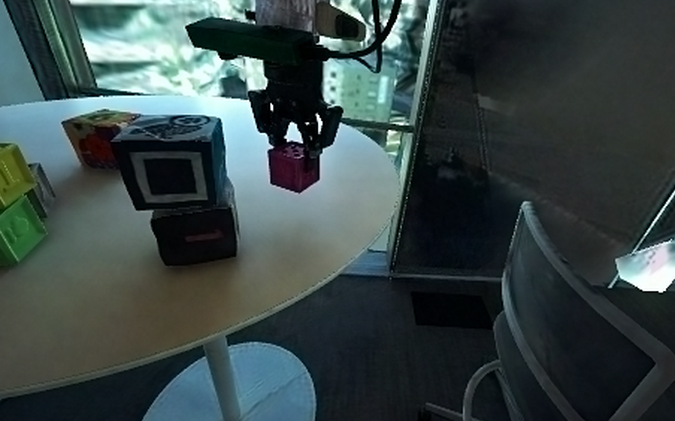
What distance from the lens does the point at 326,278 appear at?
15.40 inches

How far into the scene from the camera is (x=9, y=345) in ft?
1.053

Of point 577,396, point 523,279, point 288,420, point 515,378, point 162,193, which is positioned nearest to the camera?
point 162,193

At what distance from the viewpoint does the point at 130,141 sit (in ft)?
1.040

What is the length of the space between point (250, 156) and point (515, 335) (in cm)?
73.5

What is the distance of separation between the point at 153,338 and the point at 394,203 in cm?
37.9

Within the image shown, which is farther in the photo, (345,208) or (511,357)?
(511,357)

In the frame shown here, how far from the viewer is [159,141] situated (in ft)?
1.050

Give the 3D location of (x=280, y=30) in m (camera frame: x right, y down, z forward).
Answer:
(-0.051, -0.173, 0.301)

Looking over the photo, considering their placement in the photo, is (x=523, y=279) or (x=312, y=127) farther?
(x=523, y=279)

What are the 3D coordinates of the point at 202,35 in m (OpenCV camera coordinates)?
(-0.133, -0.180, 0.334)

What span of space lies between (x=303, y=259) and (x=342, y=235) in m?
0.074

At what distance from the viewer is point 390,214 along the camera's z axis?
0.519 meters

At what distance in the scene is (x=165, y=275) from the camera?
1.286 feet

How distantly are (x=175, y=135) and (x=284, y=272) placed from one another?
0.191m

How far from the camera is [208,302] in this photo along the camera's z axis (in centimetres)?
36.0

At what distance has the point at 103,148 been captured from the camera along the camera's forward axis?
0.569m
